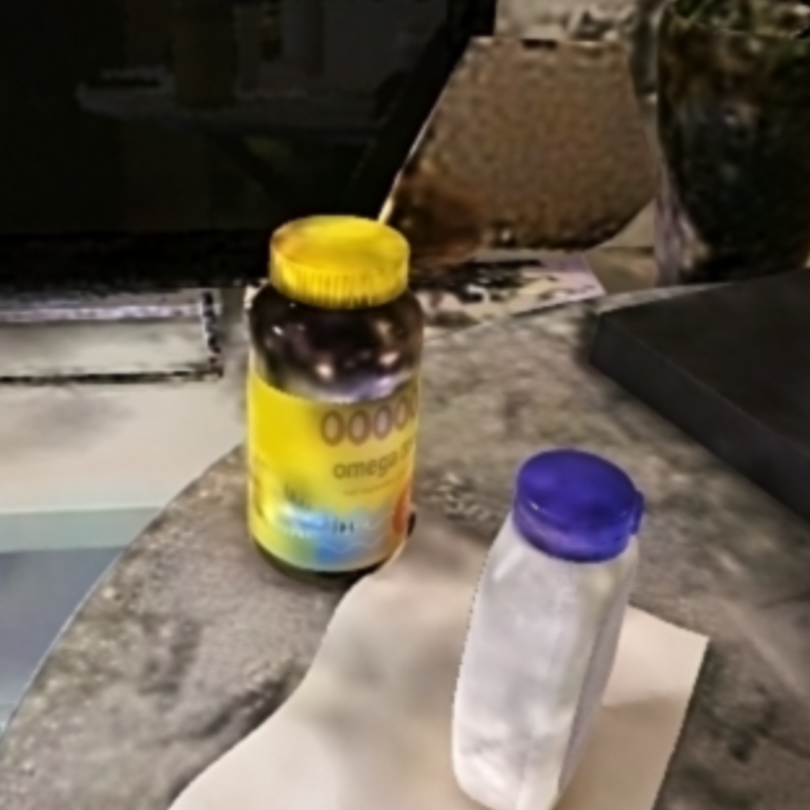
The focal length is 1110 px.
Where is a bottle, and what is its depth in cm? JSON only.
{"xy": [562, 655], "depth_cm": 35.6}
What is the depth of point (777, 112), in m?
0.86
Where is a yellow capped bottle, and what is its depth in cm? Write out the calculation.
Position in the image: (338, 388)
Edge pixels: (249, 432), (415, 438)
Size in the image = √((415 − 249)² + (438 − 432)²) = 166 px
Actual size ≈ 7.4 cm
Distance from the camera = focal length × actual size ÷ size in the image = 1110 × 7.4 ÷ 166 = 49.5 cm
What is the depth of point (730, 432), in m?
0.60
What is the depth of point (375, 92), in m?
0.95
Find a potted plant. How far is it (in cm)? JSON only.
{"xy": [761, 133], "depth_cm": 87.0}
